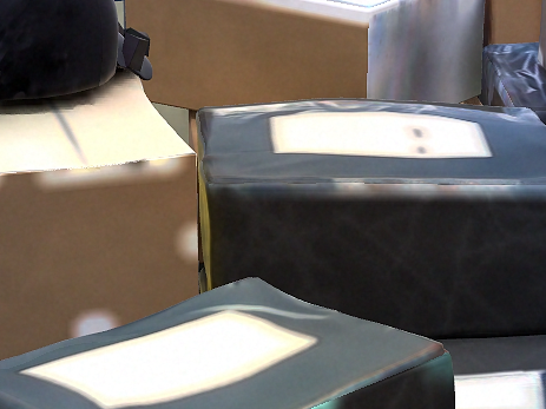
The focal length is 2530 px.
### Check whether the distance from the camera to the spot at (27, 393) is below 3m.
yes

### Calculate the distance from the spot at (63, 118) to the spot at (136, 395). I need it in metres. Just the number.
0.58

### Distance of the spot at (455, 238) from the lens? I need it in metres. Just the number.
2.31

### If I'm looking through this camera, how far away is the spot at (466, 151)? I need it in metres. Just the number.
2.38

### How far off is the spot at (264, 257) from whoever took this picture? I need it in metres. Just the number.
2.31

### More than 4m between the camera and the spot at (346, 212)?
no

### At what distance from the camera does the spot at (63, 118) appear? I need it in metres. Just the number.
2.33

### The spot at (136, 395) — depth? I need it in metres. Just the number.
1.80

